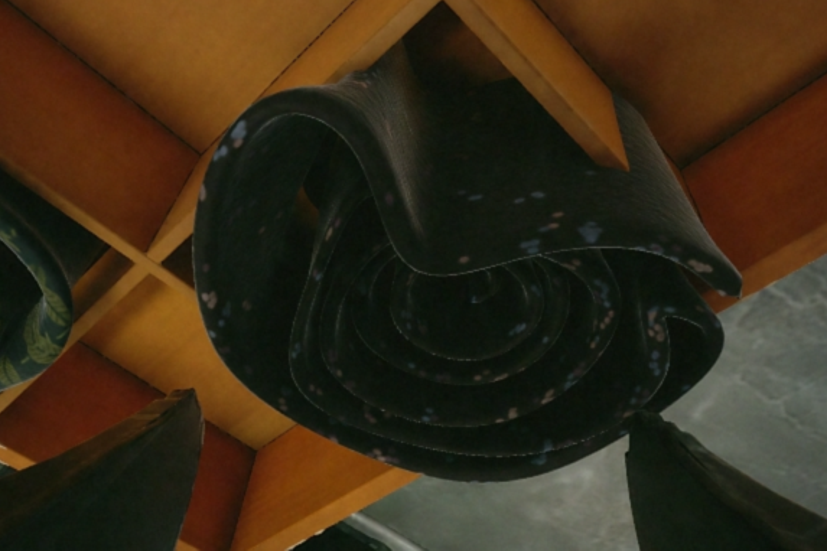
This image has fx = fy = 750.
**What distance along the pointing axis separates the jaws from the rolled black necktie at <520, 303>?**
2.7 cm

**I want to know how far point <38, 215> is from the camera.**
15.5 cm

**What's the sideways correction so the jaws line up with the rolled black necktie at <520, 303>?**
right by 2.2 cm

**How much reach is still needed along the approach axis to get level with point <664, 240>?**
0.9 cm

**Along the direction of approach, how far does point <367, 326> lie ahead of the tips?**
2.2 cm

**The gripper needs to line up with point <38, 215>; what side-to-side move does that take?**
left by 7.8 cm

